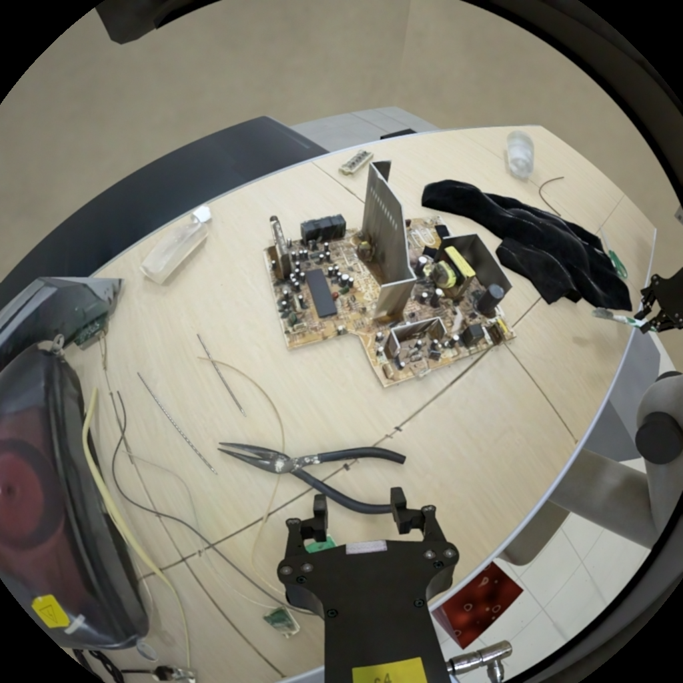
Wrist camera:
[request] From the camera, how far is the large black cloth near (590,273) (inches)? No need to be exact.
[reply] 13in from the camera.
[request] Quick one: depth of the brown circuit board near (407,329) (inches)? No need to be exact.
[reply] Close to 11in.
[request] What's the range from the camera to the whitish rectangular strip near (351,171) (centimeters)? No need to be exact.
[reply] Close to 41cm.
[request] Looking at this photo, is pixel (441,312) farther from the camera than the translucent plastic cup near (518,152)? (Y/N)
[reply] N
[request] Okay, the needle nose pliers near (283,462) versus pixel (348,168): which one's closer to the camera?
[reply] The needle nose pliers near (283,462) is closer to the camera.
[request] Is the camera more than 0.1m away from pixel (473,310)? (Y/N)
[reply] Y
